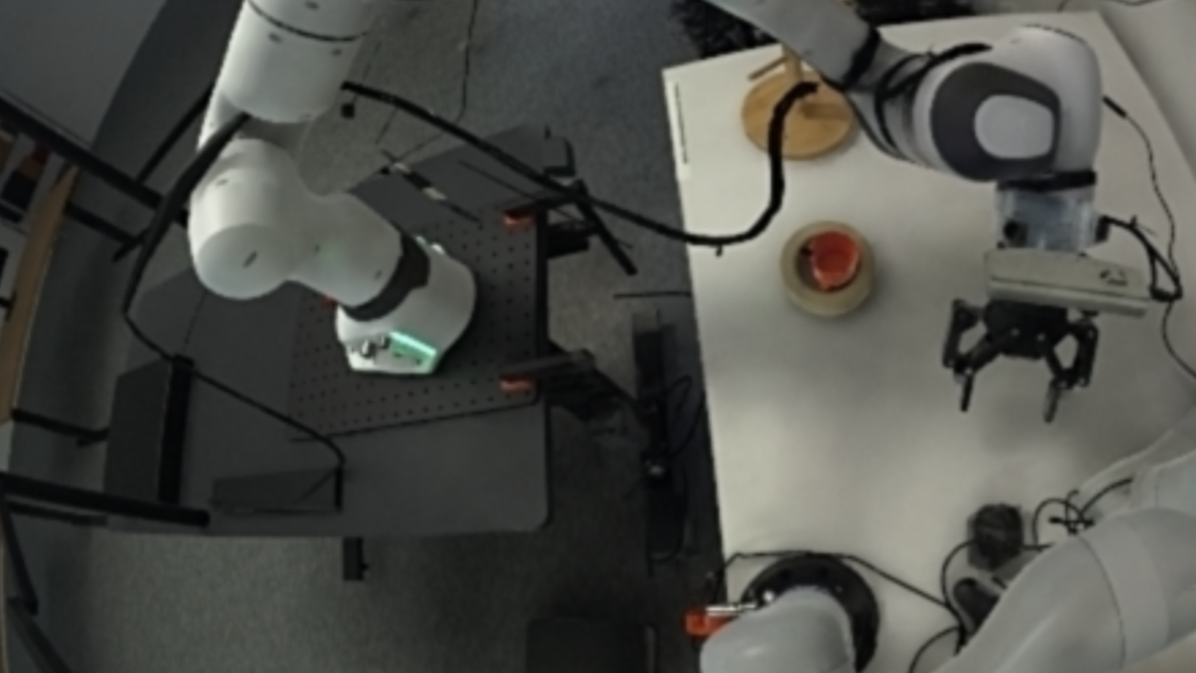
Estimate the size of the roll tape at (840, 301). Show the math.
Actual span ≈ 11.3 cm
Edges: (779, 268), (873, 268)
Span in the image = 873 − 779 = 94 px
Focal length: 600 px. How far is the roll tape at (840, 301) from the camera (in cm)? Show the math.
Depth = focal length × actual span / span in the image = 600 × 11.3 / 94 = 72.1 cm
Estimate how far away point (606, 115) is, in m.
1.89
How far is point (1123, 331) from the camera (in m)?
0.58
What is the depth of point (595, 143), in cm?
187.3
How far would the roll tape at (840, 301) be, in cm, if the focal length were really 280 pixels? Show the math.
Depth = focal length × actual span / span in the image = 280 × 11.3 / 94 = 33.7 cm
